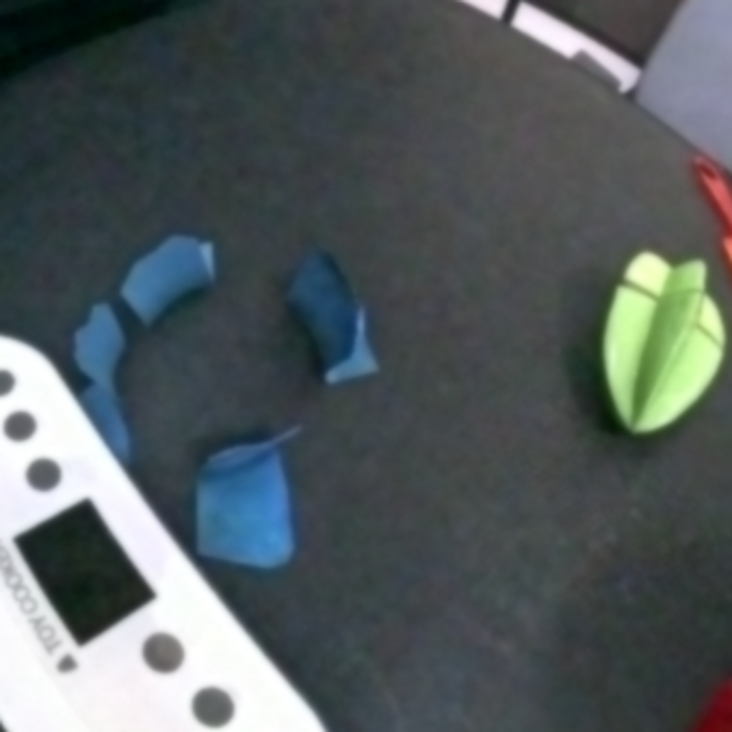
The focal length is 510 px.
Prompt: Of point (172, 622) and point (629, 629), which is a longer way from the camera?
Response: point (629, 629)

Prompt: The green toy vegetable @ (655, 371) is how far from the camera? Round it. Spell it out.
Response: fifteen centimetres

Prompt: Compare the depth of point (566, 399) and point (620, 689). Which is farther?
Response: point (566, 399)

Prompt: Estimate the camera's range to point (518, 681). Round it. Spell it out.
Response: twelve centimetres

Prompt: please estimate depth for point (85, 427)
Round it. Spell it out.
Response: eleven centimetres

